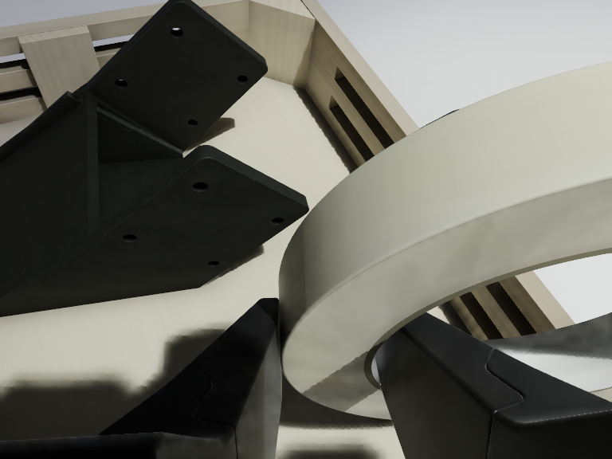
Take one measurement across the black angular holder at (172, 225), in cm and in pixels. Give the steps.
True span ≈ 10.4 cm
Edges: (66, 92), (201, 286)
Span in pixels = √((201 − 66)² + (286 − 92)²) = 236 px
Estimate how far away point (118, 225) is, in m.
0.17
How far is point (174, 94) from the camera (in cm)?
23.0
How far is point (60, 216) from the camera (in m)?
0.19
